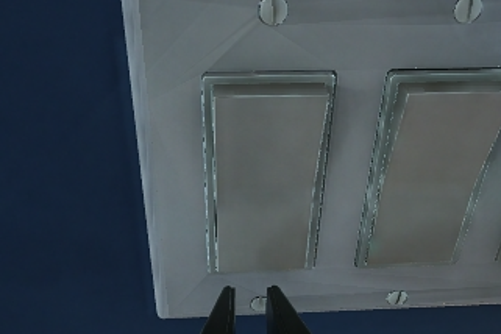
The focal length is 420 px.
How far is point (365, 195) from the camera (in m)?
0.124
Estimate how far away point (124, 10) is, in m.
0.098
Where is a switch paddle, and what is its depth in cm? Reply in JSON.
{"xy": [252, 159], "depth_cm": 11.0}
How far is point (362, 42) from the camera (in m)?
0.102
